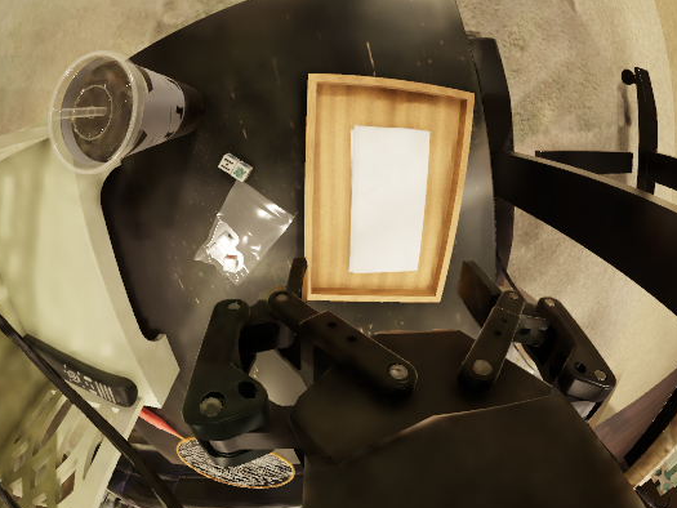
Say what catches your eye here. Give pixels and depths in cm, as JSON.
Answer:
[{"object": "wooden tray wall", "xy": [405, 293], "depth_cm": 36.8}, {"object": "clear packet", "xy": [239, 235], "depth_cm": 33.0}, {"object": "racket", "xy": [146, 414], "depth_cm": 47.0}, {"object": "white paper", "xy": [396, 185], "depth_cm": 31.7}]

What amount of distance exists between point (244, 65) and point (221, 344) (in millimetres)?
298

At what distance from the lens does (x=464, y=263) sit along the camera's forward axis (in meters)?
0.16

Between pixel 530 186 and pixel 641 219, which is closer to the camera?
pixel 641 219

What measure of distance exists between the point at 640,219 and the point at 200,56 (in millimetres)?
519

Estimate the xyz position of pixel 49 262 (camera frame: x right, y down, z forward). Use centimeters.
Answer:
(-35.7, 0.5, 25.5)

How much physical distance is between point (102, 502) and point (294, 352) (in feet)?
5.46

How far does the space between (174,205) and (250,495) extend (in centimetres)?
99.7

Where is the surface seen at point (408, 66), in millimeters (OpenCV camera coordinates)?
(75, -200, 276)

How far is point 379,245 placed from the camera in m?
0.35

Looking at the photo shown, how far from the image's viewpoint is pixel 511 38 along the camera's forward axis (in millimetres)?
553

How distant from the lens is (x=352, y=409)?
7.1 centimetres

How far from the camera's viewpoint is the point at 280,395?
465mm

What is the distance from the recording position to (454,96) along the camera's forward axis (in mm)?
267

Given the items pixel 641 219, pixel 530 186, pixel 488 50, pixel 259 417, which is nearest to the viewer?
pixel 259 417

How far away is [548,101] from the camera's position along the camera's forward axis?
62.2cm

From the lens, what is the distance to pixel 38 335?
30.3 cm
